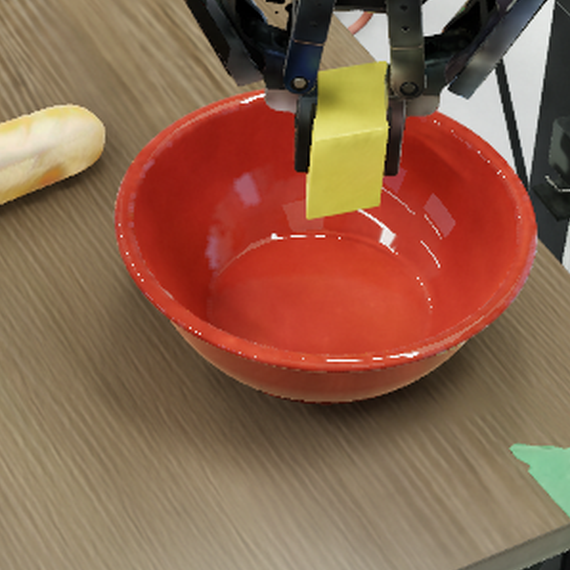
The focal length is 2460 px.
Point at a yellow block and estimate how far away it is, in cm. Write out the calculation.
Location: (343, 173)
Edges: (341, 214), (357, 65)
Size in pixels = sqrt((357 - 341)^2 + (214 - 65)^2) = 150 px
True size: about 5.5 cm
Depth = focal length * true size / size in pixels = 2460 * 5.5 / 150 = 90.2 cm
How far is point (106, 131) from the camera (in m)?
1.044
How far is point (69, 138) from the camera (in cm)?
100.8
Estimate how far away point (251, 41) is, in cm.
85.9
